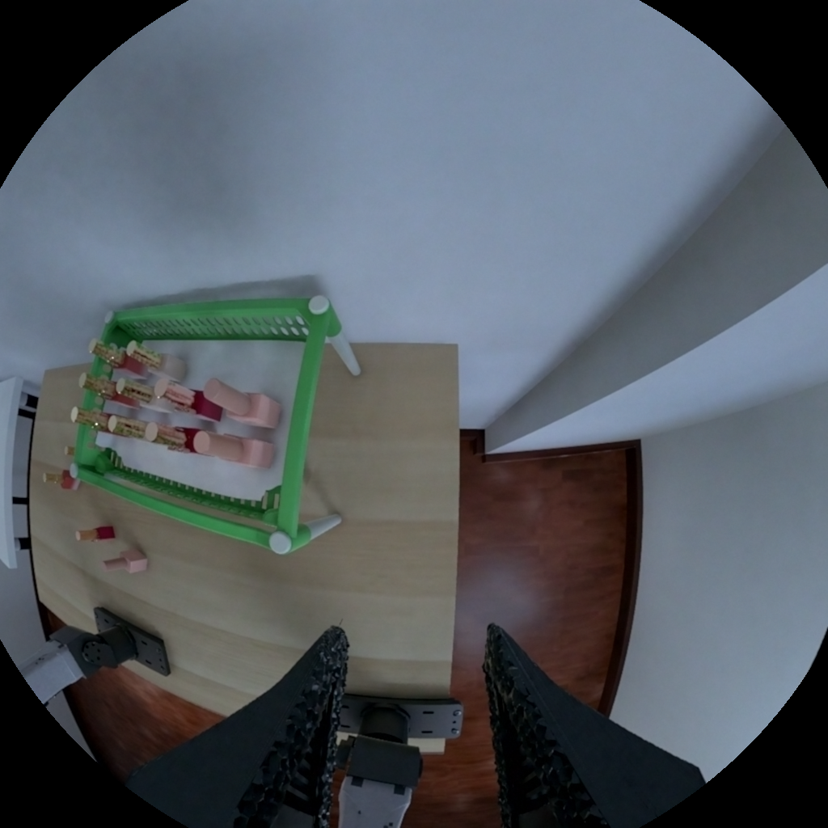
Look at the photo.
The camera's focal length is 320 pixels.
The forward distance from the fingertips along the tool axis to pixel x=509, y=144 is 0.100 m.
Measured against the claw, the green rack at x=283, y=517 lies left.
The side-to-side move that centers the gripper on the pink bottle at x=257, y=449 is 0.123 m left.
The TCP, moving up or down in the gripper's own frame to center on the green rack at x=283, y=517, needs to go 0.034 m down.
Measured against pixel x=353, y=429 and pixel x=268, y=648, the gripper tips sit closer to pixel x=353, y=429.
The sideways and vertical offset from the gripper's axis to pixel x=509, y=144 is 0.053 m right and 0.201 m up.
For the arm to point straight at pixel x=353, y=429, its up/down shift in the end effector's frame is 0.027 m down.
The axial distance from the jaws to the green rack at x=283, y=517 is 0.121 m.
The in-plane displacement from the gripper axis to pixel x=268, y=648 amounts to 0.197 m left and 0.301 m down.
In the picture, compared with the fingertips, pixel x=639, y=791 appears lower.
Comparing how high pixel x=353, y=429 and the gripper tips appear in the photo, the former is higher.
